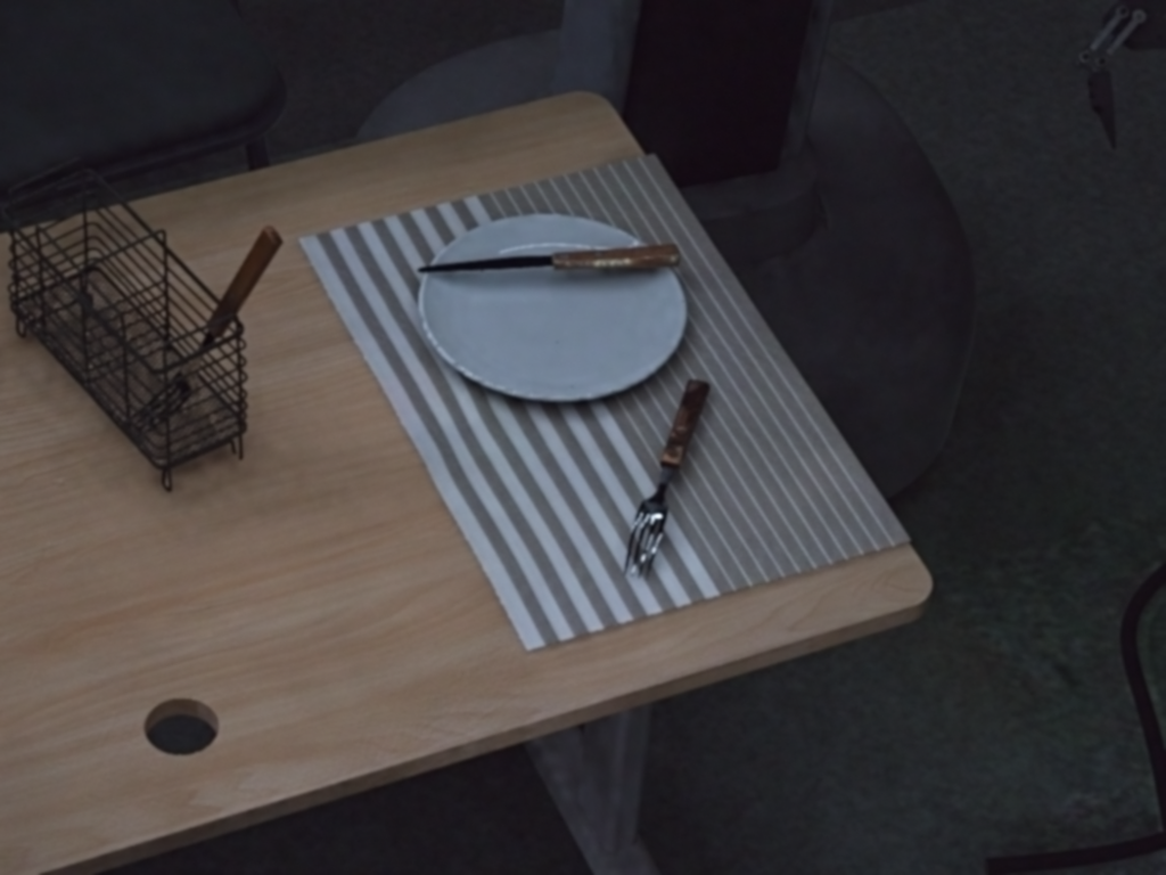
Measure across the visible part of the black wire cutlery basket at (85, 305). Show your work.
Physical span ≈ 24.9 cm
Edges: (8, 194), (242, 441)
Apparent span = √((242 − 8)² + (441 − 194)²) = 340 px
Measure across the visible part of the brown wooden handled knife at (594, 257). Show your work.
Physical span ≈ 16.4 cm
Edges: (465, 261), (679, 255)
Apparent span = √((679 − 465)² + (261 − 255)²) = 214 px
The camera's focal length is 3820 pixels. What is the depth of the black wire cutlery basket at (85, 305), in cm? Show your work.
Depth = focal length × physical span ÷ apparent span = 3820 × 24.9 ÷ 340 = 279.8 cm
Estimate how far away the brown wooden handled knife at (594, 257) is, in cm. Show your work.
Depth = focal length × physical span ÷ apparent span = 3820 × 16.4 ÷ 214 = 292.7 cm
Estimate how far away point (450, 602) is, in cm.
270.4
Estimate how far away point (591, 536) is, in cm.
275.3
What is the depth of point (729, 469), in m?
2.808
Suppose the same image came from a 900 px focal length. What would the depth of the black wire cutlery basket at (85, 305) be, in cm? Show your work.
Depth = focal length × physical span ÷ apparent span = 900 × 24.9 ÷ 340 = 65.9 cm
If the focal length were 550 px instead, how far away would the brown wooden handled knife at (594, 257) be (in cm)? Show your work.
Depth = focal length × physical span ÷ apparent span = 550 × 16.4 ÷ 214 = 42.1 cm
